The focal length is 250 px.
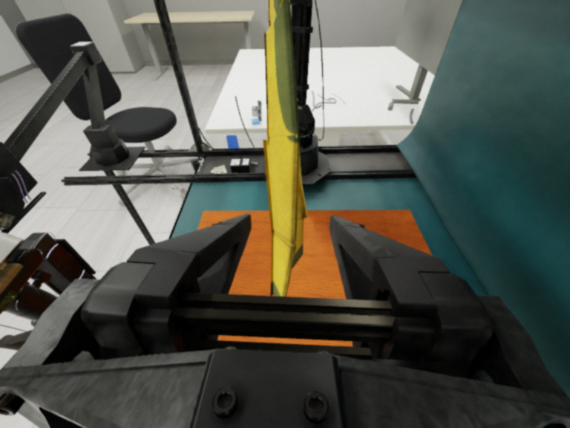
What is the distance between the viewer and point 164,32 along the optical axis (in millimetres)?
643

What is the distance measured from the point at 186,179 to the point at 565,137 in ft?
2.752

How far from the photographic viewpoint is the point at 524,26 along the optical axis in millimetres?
466

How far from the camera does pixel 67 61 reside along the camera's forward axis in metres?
1.448

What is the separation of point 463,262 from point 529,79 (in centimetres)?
37.2

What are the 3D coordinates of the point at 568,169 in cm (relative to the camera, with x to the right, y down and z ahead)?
(44.6, -7.1, 40.0)

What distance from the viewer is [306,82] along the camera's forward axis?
0.612m

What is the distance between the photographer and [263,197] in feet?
2.418

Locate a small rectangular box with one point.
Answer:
(246, 166)

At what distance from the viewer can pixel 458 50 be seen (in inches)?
25.21

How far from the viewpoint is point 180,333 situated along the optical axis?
0.088 meters

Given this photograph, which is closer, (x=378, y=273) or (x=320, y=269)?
(x=378, y=273)

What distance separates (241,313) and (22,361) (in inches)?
2.39

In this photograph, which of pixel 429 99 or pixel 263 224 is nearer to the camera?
pixel 263 224

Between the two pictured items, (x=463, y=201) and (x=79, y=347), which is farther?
(x=463, y=201)

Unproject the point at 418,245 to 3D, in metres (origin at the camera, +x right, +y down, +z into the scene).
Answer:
(0.251, 0.059, 0.477)

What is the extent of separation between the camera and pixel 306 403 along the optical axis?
4.4 centimetres

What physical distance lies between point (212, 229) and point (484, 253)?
63.3cm
